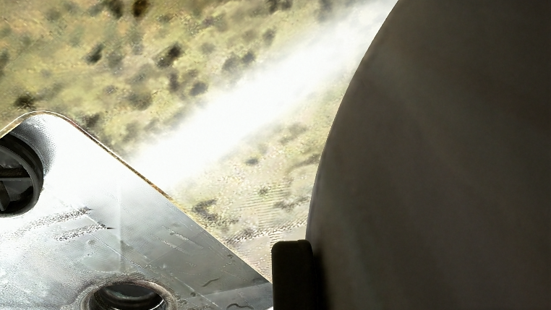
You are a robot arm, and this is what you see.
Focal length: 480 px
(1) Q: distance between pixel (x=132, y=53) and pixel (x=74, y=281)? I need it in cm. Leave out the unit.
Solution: 40.0
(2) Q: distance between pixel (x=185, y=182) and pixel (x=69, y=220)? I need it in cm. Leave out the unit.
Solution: 26.6
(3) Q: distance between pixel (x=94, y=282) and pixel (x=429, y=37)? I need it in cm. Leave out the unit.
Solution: 52.9
